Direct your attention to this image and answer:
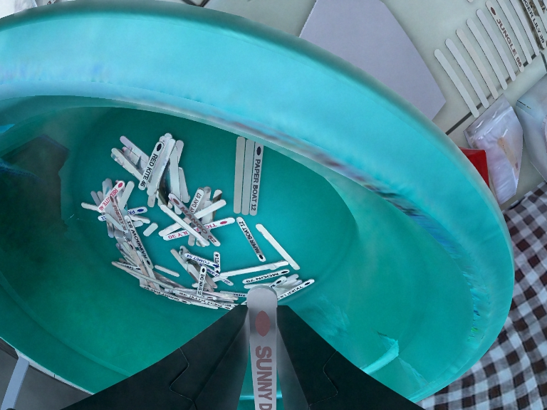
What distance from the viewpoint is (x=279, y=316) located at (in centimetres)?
7.8

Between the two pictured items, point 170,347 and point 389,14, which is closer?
point 389,14

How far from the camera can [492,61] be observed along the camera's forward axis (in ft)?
0.794

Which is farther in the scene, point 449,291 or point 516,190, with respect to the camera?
point 516,190

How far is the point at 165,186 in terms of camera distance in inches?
13.64

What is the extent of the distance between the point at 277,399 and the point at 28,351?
0.412 meters

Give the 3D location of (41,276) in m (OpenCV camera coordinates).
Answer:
(-0.328, 0.101, 0.296)

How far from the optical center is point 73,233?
0.369 meters

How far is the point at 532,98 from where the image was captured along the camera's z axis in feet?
0.803

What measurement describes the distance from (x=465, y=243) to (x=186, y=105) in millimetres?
99

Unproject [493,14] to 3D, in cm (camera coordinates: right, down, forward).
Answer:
(25.9, -22.4, 20.5)

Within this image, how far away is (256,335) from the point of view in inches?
3.59

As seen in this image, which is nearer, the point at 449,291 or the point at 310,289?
the point at 449,291

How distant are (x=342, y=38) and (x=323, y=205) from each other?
0.698ft

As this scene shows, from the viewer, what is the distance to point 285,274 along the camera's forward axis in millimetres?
465

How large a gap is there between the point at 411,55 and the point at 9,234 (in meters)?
0.477

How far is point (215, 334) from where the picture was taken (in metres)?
0.064
